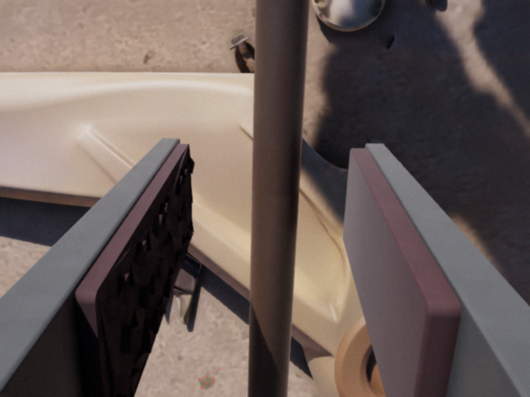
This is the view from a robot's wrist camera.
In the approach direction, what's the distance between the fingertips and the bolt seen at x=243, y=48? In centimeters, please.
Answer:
24.6 cm or so.
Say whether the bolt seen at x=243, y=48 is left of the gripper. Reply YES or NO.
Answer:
YES
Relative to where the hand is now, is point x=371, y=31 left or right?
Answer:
Right for point x=371, y=31.
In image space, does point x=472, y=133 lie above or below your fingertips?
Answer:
In the photo, point x=472, y=133 is above the fingertips.
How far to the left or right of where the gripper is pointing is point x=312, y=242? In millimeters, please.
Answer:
My estimate is 23 mm right.
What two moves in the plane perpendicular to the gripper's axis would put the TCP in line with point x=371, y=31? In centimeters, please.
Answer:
Shift 6.1 cm right and 1.7 cm up.
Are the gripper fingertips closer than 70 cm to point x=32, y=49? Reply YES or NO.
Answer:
YES
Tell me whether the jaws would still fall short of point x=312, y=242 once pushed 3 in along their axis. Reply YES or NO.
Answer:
YES
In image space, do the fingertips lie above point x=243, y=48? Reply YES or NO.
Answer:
NO.
